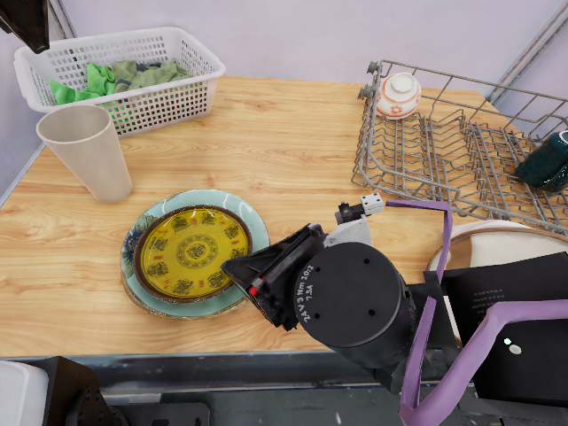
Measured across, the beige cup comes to 85 millimetres.
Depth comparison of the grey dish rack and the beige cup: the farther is the grey dish rack.
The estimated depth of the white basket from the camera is 498 millimetres.
